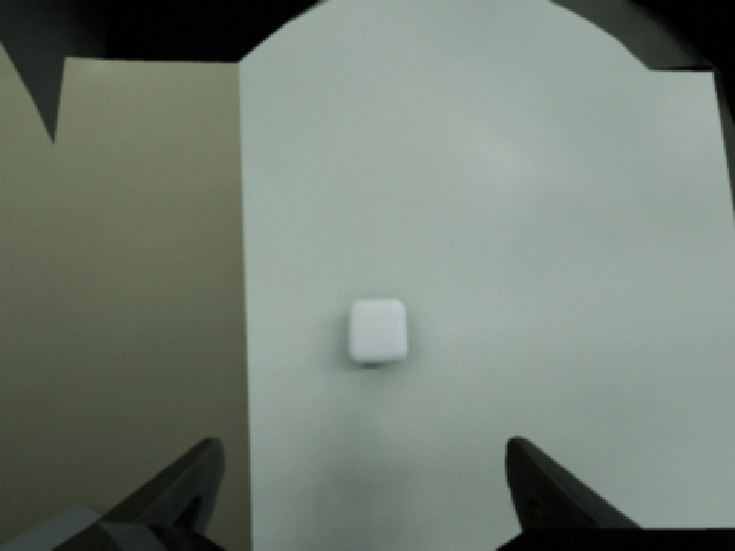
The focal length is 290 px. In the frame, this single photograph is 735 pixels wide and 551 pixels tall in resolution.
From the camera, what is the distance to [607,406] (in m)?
0.179

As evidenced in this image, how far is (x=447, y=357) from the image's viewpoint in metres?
0.184

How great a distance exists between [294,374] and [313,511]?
0.239ft

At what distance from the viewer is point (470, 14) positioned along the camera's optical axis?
279mm

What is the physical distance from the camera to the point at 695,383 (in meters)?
0.185

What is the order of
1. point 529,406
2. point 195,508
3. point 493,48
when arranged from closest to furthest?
point 195,508 → point 529,406 → point 493,48

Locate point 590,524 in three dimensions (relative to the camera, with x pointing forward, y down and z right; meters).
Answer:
(0.062, 0.052, 0.047)

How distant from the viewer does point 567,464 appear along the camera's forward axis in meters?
0.169

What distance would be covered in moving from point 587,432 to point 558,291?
86mm

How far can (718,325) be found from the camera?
0.644 feet

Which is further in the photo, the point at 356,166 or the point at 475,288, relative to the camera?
the point at 356,166

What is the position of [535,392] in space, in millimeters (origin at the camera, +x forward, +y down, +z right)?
(180, 72, 102)

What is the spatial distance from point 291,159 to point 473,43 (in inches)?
8.01

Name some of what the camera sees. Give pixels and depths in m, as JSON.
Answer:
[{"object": "white rounded cube", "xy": [372, 343], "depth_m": 0.146}]

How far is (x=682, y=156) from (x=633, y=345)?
166 millimetres

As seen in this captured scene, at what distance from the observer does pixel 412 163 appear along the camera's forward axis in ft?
0.743

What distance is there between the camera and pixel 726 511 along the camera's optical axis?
0.541 ft

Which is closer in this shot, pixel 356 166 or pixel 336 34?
pixel 356 166
